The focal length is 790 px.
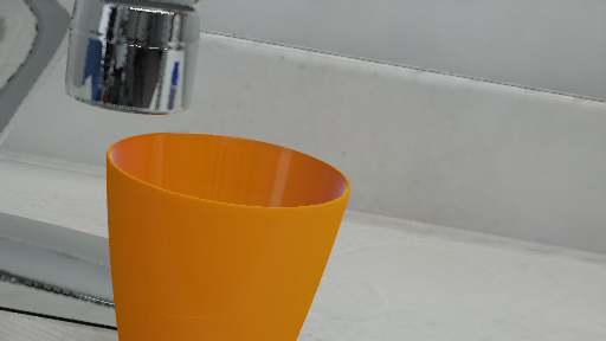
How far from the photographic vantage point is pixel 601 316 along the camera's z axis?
39.0 centimetres

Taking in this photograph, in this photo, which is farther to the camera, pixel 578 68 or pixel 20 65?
pixel 578 68

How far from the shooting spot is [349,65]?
0.451 metres

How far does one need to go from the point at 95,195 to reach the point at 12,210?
0.166ft

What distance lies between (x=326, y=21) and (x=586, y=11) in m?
0.150

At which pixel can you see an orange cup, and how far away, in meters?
(211, 268), 0.222 meters

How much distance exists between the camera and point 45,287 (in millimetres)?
295

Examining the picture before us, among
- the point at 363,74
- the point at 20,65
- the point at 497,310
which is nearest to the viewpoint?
the point at 20,65

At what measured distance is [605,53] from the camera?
18.09 inches

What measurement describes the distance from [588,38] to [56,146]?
12.56 inches

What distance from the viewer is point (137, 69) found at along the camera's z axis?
4.91 inches

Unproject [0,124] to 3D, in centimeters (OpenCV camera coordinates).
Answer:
(-9.1, -1.4, 23.7)

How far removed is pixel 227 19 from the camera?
1.514ft

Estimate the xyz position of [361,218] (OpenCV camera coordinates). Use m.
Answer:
(0.035, 0.029, 0.472)

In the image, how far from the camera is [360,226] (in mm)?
459

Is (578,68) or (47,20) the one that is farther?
(578,68)

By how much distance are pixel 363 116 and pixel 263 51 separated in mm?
69

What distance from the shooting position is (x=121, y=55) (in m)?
0.124
